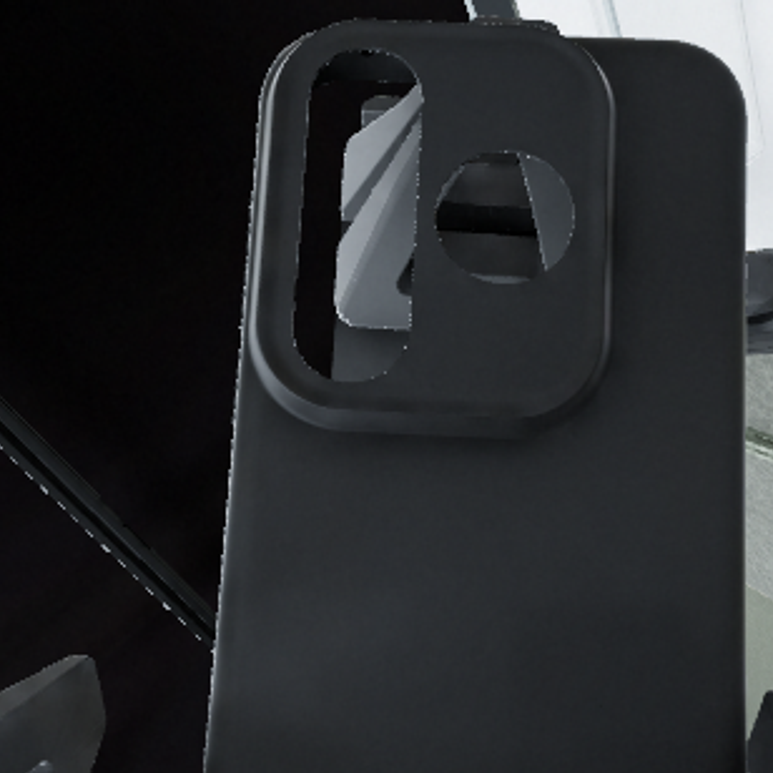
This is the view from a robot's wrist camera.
The distance from the camera to the surface at [279, 350] is 103 mm.
In the pointing direction, the distance still to close between the jaws and the surface at [764, 3] is 285 mm.
You point straight at the surface at [530, 124] after moving 15 mm to the right and 78 mm up.
With the gripper as reference, the surface at [279, 350] sits to the left.
The surface at [764, 3] lies to the gripper's right.
